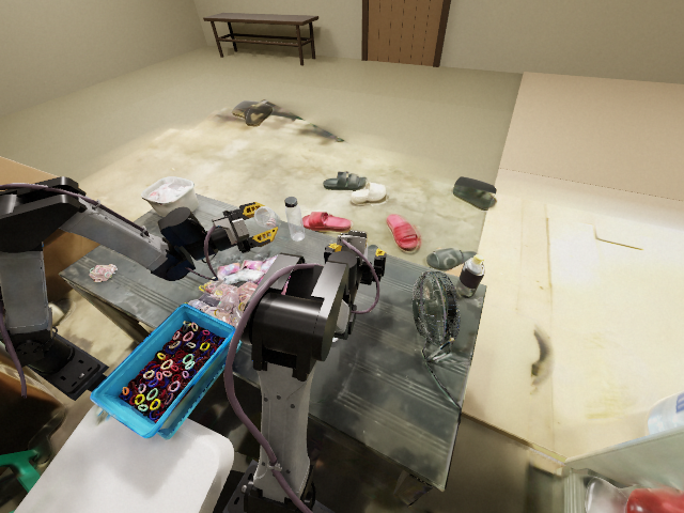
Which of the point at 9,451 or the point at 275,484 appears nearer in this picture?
the point at 275,484

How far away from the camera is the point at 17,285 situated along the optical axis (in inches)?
20.14

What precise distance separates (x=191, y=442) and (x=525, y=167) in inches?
85.49

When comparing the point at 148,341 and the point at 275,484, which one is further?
the point at 148,341

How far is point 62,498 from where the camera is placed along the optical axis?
0.526 metres

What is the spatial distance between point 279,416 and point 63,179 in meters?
0.542

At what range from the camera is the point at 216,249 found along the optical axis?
70.3 centimetres

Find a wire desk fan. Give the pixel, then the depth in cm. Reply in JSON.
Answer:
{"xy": [440, 309], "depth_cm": 61.7}

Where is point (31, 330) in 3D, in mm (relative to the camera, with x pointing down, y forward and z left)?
(142, 563, 593)

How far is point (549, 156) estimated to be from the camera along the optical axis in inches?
76.94

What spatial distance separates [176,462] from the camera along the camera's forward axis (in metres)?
0.556

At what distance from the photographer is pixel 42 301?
0.552 meters

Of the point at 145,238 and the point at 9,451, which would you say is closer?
the point at 145,238

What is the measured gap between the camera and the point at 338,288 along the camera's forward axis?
33.3cm

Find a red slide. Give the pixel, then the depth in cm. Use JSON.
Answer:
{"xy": [394, 221], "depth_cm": 158.2}

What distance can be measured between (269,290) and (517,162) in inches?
82.63

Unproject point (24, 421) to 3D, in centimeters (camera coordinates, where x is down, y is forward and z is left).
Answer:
(50.7, 90.6, 97.7)

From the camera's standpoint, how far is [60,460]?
566 millimetres

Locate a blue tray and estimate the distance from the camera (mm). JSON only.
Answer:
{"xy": [118, 379], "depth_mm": 593}

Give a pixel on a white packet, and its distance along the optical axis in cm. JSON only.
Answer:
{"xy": [227, 280], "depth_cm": 81.4}

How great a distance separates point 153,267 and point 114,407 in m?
0.271
